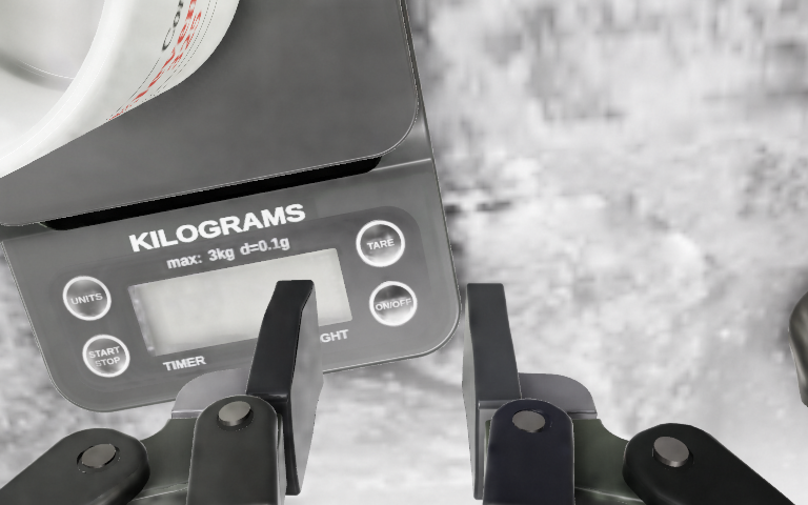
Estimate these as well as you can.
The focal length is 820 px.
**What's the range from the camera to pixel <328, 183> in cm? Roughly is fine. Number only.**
24

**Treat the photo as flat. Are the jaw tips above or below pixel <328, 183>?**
Below

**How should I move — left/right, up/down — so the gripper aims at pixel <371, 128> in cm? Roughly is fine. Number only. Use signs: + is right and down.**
-1, -2

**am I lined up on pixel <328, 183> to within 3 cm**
Yes

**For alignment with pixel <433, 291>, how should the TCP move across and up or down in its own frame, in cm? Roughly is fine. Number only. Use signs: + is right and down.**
1, 4

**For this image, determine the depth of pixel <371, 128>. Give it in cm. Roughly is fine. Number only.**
22

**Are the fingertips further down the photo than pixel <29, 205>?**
Yes

